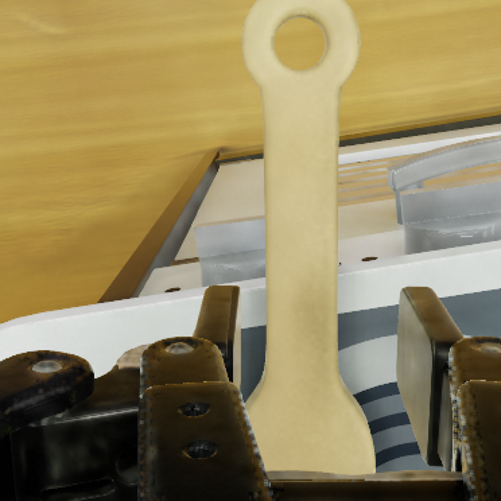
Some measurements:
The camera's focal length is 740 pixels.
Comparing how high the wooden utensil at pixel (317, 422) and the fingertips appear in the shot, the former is lower.
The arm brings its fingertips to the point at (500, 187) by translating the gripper 6.5 centimeters to the right, 1.6 centimeters up and 9.3 centimeters forward.
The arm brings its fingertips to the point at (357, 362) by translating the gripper 1.3 centimeters to the right, 2.5 centimeters down and 4.2 centimeters forward.
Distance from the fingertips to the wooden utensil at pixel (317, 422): 4.9 centimeters.
